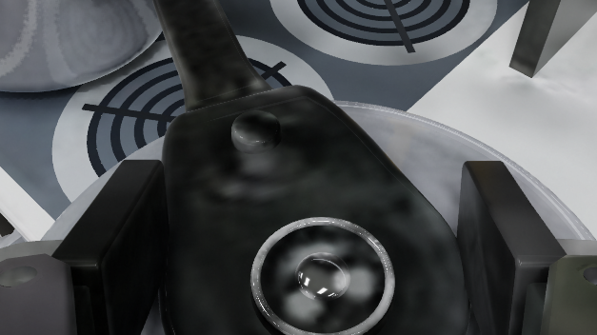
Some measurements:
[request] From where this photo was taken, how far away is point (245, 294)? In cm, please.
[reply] 11.3 cm
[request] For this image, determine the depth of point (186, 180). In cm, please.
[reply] 13.2 cm
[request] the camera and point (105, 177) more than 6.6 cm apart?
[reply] yes
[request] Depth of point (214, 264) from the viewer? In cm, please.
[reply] 11.7 cm
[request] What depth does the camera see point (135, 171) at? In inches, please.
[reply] 4.3 in
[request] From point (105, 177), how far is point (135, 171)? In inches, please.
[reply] 1.7 in
